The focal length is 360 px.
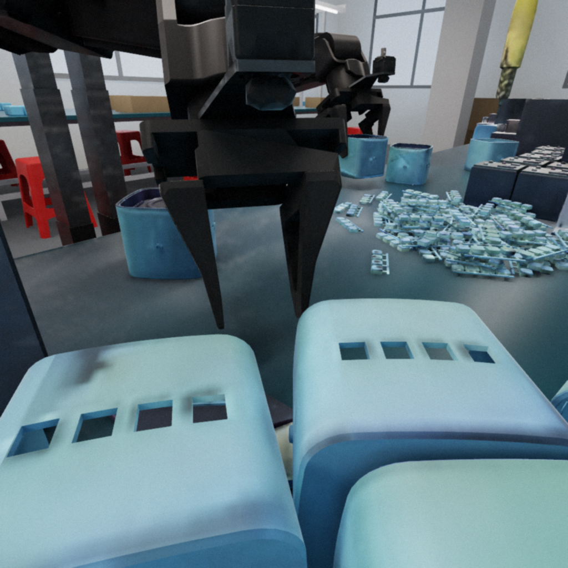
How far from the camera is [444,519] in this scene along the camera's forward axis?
0.227ft

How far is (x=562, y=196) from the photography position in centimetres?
47.0

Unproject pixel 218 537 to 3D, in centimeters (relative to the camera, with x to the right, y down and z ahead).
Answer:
(-1.2, 4.6, 6.6)

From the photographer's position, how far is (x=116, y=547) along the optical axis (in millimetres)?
63

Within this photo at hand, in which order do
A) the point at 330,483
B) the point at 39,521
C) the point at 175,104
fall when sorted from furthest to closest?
the point at 175,104 → the point at 330,483 → the point at 39,521

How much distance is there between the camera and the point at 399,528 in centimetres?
6.9

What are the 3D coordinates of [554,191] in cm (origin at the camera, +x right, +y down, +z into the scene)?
(35.2, -12.1, 47.3)

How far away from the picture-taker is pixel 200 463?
0.08m

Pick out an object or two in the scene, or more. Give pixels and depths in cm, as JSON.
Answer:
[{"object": "blue speaker box", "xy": [369, 160], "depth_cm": 61.1}, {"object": "button strip", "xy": [379, 265], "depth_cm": 34.2}]

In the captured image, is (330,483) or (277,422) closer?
(330,483)

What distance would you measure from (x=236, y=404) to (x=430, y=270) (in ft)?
0.97

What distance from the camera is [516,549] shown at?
64 mm

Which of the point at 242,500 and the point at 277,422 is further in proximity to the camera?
the point at 277,422

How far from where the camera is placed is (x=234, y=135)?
174 mm

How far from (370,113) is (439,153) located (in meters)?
0.51

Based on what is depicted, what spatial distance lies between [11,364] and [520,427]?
0.19 m

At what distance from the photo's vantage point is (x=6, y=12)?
10.38 inches

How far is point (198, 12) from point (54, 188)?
73.5cm
